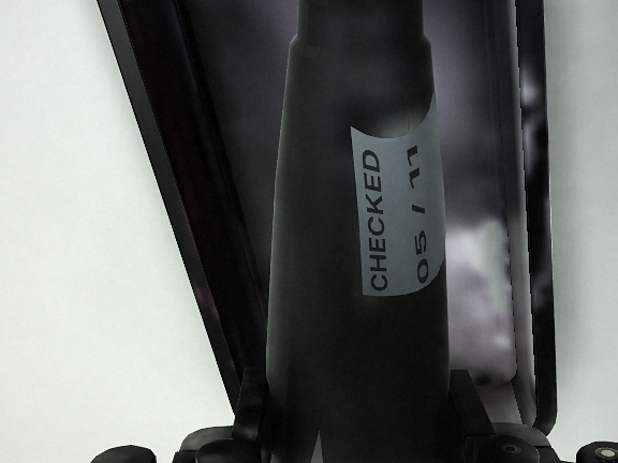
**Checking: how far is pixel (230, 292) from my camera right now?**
275 mm

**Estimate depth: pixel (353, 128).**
144 mm

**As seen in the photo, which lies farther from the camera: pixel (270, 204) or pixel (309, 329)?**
pixel (270, 204)

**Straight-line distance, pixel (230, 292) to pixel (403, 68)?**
150 mm

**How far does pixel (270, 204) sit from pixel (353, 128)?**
128 mm

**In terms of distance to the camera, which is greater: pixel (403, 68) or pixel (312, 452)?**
pixel (312, 452)

